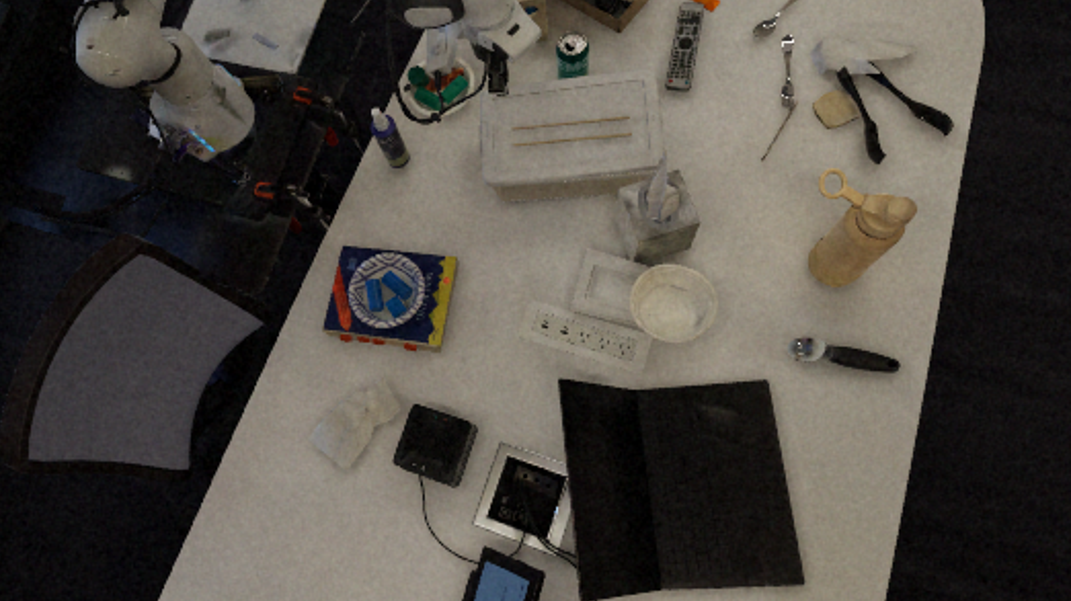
Query: What would the white container lid at pixel <552, 99> measure tip to tip? Measure in m.
Result: Roughly 0.34 meters.
Query: From the camera, how far is the white container lid at pixel <552, 99>? Measure in m.
Result: Roughly 1.40 meters.
Query: The white rectangular panel at pixel <236, 37> and the grey tissue box at pixel <649, 230>: which of them is farther from the lens?
Result: The white rectangular panel.
